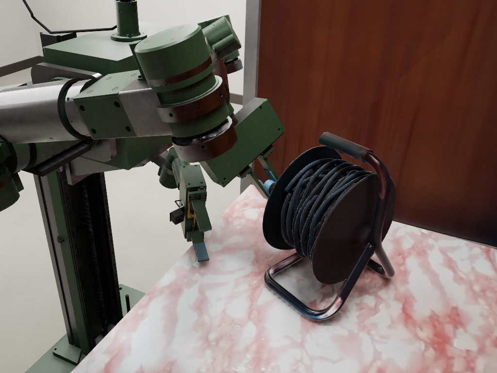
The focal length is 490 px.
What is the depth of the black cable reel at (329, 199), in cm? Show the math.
Real size ≈ 33.0 cm
Endpoints: (327, 318), (331, 133)
Apparent size = sqrt((331 - 327)^2 + (318 - 133)^2) = 185 px
Distance from the camera = focal length * real size / apparent size = 490 * 33.0 / 185 = 87.4 cm
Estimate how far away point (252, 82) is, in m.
1.258
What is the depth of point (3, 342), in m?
1.762
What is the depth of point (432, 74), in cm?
107.7
